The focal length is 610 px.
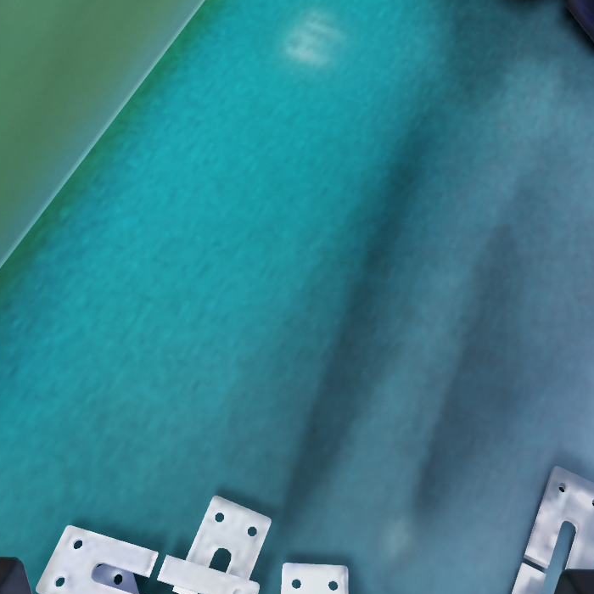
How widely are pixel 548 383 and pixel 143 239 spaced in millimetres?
142

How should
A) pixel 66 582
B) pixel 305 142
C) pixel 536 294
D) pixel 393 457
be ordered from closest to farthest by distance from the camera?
pixel 66 582 → pixel 393 457 → pixel 536 294 → pixel 305 142

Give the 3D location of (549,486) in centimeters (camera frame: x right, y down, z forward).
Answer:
(7.4, 5.6, 17.8)

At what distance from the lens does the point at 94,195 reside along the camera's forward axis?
0.215 m

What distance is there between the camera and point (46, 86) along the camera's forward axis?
0.232 metres

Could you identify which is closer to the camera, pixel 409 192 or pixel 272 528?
pixel 272 528

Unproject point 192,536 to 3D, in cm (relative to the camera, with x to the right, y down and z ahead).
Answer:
(-3.0, 6.9, 17.4)

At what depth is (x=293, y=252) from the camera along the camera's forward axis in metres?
0.209

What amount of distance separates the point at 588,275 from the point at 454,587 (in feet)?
0.367

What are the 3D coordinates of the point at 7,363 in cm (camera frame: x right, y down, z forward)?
(-9.1, 2.1, 19.2)

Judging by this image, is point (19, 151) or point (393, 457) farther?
point (19, 151)

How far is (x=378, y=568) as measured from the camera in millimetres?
173

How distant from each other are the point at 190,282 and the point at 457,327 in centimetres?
9.0

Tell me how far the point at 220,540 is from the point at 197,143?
0.447ft

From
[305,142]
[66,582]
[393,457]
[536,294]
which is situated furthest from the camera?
[305,142]

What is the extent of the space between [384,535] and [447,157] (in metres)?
0.134

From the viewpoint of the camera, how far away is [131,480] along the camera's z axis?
0.180 m

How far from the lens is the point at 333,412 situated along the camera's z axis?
0.619 ft

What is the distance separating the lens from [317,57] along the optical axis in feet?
0.790

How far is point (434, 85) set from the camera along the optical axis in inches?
9.34

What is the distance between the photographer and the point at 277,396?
190 millimetres

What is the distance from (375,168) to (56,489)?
0.491 ft

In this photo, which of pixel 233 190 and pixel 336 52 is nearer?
pixel 233 190
